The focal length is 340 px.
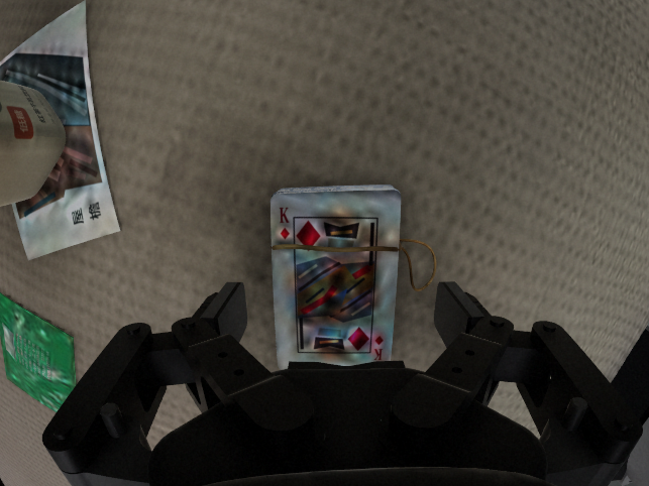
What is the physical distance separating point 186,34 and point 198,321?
134mm

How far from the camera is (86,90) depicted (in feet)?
0.464

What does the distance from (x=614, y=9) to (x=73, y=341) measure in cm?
40.9

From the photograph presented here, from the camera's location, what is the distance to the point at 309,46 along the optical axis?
0.457 feet

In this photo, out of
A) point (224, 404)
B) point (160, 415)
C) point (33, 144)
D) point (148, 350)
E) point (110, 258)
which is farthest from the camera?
point (160, 415)

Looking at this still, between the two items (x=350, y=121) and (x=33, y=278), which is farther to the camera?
(x=33, y=278)

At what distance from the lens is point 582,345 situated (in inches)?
6.96

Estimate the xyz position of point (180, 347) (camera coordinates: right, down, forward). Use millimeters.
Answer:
(-44, 31, 93)

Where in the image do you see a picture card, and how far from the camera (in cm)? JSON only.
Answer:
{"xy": [47, 53], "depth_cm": 13.4}

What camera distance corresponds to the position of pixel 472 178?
0.502ft

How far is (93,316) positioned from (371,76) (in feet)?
0.683

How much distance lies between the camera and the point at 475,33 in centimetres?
13.4

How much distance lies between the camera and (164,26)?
5.34 inches

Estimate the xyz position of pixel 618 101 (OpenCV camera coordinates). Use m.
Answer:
(0.171, -0.086, 0.136)

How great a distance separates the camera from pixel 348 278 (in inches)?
5.89

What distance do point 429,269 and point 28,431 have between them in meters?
0.401

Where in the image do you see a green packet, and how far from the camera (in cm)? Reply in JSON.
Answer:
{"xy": [44, 350], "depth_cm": 18.2}

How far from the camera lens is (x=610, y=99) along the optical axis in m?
0.137

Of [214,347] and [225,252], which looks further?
[225,252]
